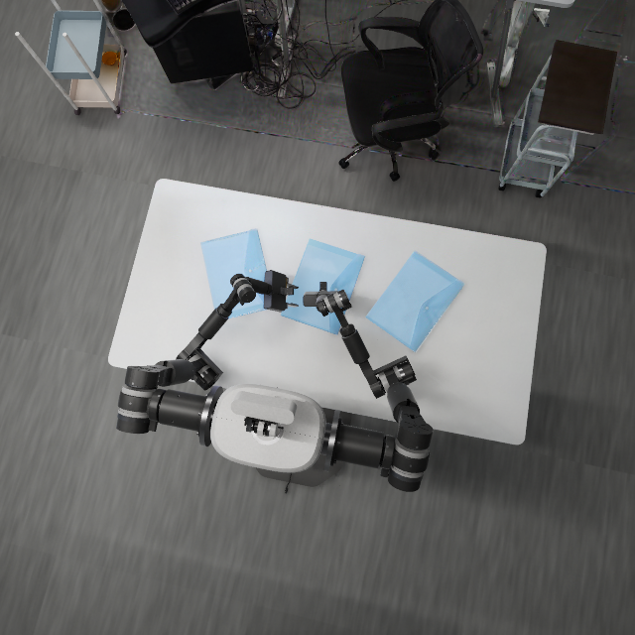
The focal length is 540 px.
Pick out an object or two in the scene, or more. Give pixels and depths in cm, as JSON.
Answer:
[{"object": "office chair", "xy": [397, 80], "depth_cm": 268.3}, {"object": "trolley", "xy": [572, 91], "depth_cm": 240.3}, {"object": "light blue document pouch", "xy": [437, 287], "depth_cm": 213.7}]

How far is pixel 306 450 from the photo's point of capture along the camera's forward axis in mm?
1441

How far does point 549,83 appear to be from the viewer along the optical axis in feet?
7.921

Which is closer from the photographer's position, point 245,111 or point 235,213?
point 235,213

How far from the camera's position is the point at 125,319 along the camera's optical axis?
214.6 centimetres

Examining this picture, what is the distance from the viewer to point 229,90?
3.203m

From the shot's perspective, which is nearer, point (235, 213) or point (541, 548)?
point (235, 213)

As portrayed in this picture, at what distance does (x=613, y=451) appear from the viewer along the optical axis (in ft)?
8.935

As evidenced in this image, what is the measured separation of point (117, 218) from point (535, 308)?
2.245m

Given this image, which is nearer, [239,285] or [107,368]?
[239,285]

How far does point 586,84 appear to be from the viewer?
2.407m

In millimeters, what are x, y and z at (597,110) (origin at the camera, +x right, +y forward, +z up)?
(1227, 2379, 906)

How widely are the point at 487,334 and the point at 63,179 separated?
8.202 ft

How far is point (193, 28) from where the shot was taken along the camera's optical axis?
9.043ft

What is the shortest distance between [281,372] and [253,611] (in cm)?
132.6

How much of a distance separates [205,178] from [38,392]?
147.1 cm

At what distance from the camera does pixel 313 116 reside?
3.154 metres

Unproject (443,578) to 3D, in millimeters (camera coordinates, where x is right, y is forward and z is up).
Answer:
(606, 2623, -1262)
